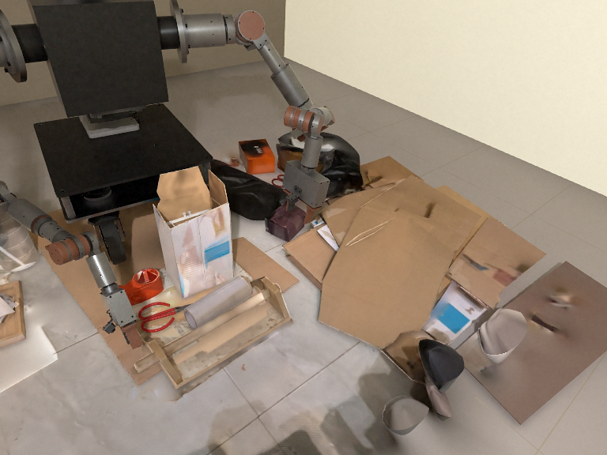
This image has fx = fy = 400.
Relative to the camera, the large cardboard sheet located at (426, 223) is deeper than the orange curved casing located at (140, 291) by 24.8 centimeters.
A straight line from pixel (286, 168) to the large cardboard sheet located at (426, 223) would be 62.9 centimeters long.
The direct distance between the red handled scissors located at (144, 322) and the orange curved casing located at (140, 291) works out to 10.3 centimeters.
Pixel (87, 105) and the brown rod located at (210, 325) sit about 71.3 centimeters from each other.
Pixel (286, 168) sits 120.0 centimeters from the camera.
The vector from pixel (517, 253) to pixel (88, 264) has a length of 136.6 centimeters.
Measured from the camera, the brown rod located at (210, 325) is 119.0 centimeters away.
